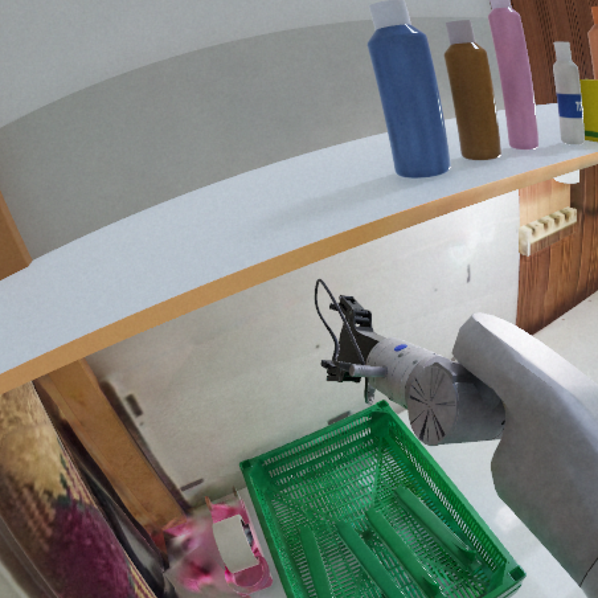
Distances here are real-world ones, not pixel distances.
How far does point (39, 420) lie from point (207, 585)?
0.391m

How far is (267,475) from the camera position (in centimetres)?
67.2

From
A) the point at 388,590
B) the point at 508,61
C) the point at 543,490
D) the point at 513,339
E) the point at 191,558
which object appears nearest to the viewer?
the point at 543,490

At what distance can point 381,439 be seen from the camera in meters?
0.707

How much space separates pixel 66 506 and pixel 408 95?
510 mm

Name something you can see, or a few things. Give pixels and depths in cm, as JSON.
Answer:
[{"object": "green elongated block", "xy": [402, 495], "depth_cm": 57.0}, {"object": "blue bottle", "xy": [425, 121], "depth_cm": 27.9}, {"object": "rolled woven mat", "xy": [94, 594], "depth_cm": 34.3}]

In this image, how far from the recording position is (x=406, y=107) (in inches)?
10.88

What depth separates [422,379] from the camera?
299mm

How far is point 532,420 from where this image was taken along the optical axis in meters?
0.201

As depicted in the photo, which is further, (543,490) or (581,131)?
(581,131)

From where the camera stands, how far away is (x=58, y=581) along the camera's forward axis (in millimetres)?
323

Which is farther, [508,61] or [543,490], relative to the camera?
[508,61]

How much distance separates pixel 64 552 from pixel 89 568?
39 millimetres

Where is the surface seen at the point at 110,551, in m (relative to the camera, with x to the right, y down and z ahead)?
(-0.224, 0.305, 0.395)

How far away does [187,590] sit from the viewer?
52.8 cm

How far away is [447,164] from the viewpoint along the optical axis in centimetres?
30.0

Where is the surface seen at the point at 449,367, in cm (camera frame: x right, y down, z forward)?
(10.9, 4.7, 28.1)

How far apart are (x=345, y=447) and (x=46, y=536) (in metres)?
0.522
